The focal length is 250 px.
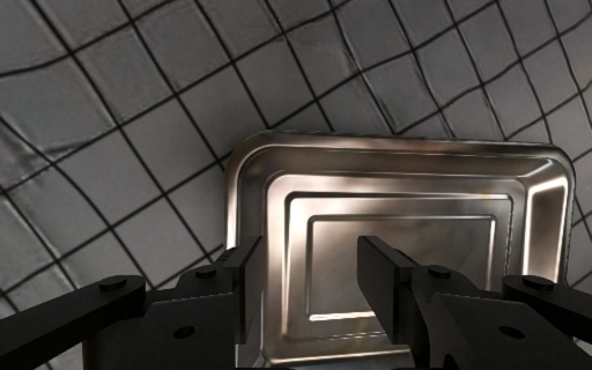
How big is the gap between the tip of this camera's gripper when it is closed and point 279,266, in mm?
75

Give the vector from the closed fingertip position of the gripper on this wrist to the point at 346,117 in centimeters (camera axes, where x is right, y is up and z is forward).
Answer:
(2.8, 7.8, 7.0)

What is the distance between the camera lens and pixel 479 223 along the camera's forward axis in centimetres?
19.0

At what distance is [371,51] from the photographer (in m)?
0.168

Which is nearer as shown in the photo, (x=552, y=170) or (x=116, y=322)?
(x=116, y=322)

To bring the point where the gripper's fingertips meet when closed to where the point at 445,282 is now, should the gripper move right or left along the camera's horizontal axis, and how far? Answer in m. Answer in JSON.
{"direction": "right", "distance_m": 0.027}

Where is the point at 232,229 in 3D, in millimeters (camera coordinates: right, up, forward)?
(-38, -27, 146)

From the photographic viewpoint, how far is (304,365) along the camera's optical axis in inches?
6.86

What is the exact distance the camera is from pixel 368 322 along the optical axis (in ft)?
0.593

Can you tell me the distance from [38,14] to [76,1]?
0.070 ft

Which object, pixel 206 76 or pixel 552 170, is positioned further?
pixel 552 170

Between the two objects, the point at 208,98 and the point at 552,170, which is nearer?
the point at 208,98

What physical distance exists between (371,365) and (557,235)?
0.173m

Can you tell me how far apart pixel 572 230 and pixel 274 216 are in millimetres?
251

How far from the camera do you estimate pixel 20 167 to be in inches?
5.60

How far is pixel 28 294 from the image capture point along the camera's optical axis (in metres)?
0.148

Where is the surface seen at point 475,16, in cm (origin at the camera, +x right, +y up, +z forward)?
(13.1, 12.2, 17.8)

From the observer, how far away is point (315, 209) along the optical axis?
0.552ft

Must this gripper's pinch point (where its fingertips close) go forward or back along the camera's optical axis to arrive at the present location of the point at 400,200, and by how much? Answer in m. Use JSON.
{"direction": "forward", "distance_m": 0.078}

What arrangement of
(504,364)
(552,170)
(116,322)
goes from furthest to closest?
(552,170), (116,322), (504,364)

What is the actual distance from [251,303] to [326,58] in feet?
0.505

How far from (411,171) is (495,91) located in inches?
3.57

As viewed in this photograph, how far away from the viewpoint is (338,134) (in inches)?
6.00

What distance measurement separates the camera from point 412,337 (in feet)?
0.198

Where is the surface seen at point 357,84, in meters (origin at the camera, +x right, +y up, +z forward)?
(0.043, 0.069, 0.169)

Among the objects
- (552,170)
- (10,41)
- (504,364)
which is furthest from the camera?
(552,170)

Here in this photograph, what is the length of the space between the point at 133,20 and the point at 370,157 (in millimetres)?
167
